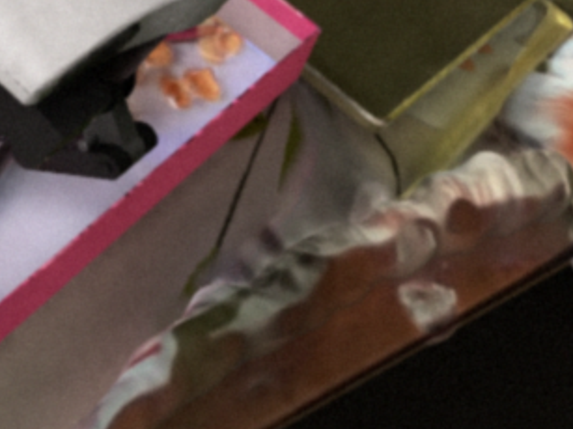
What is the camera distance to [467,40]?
88.8 centimetres

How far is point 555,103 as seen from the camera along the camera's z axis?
88.1 cm

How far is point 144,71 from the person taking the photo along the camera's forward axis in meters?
0.761

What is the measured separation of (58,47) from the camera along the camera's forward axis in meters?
0.461

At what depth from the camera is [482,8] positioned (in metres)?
0.917

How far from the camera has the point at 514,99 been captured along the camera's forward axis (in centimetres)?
89.2

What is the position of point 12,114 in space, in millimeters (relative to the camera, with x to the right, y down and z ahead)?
(-87, -32, 489)

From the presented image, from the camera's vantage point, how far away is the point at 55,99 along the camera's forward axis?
48.4 centimetres

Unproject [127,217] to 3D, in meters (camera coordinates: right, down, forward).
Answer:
(-0.070, 0.001, 0.690)

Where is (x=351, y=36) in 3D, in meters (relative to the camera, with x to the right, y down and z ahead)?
(0.035, -0.096, 0.841)

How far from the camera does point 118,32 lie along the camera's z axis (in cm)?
47.1

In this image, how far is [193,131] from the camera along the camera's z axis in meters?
0.749
